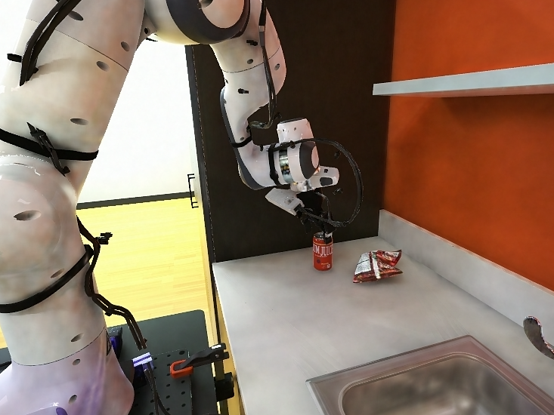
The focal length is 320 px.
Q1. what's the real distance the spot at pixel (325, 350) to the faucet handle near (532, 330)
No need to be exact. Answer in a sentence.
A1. Measured in 3D, the distance from the spot at pixel (325, 350) to the faucet handle near (532, 330) is 36 cm.

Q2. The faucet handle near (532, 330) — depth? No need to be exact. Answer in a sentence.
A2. The depth at the faucet handle near (532, 330) is 56 cm.

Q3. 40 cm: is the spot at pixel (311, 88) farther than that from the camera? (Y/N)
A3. Y

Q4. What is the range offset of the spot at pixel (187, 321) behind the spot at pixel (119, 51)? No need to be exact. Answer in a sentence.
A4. How much farther the spot at pixel (187, 321) is than the spot at pixel (119, 51) from the camera: 41 cm.

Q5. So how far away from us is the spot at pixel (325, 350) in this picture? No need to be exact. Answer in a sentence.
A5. The estimated depth of the spot at pixel (325, 350) from the camera is 65 cm.

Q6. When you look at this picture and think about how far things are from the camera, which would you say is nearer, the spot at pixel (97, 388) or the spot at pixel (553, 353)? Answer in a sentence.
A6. Looking at the spot at pixel (97, 388) and the spot at pixel (553, 353), the camera sits closer to the spot at pixel (97, 388).

